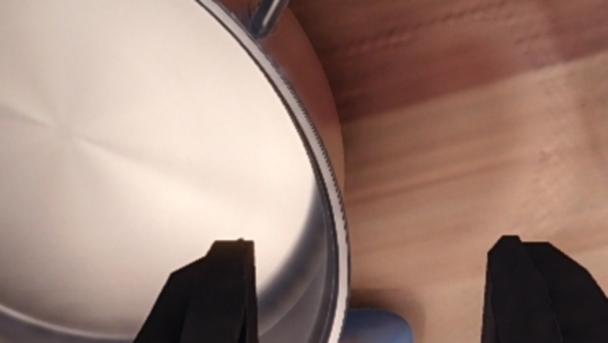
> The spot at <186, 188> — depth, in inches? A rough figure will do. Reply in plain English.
The depth of the spot at <186, 188> is 8 inches.
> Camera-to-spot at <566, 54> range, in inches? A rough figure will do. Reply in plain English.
Looking through the camera, the spot at <566, 54> is about 7 inches away.
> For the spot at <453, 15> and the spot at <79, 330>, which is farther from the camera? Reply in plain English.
Of the two, the spot at <453, 15> and the spot at <79, 330>, the farther is the spot at <79, 330>.
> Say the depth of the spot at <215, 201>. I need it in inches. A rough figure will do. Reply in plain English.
The depth at the spot at <215, 201> is 8 inches.
